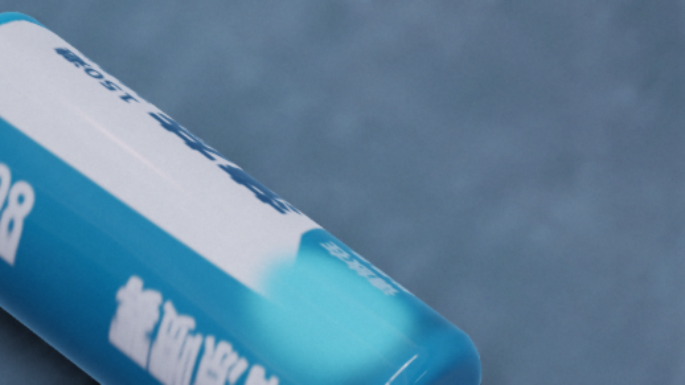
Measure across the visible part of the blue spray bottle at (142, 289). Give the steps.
Physical size: about 4.3 cm
Edges: (84, 370), (234, 164)
Apparent size = sqrt((234 - 84)^2 + (370 - 164)^2) = 255 px
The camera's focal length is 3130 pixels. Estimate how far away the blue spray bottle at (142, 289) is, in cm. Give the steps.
Depth = focal length * physical size / apparent size = 3130 * 4.3 / 255 = 52.8 cm
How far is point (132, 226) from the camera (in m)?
0.520
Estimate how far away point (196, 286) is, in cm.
51.4
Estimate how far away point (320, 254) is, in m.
0.519
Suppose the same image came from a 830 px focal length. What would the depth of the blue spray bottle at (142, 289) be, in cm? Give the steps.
Depth = focal length * physical size / apparent size = 830 * 4.3 / 255 = 14.0 cm
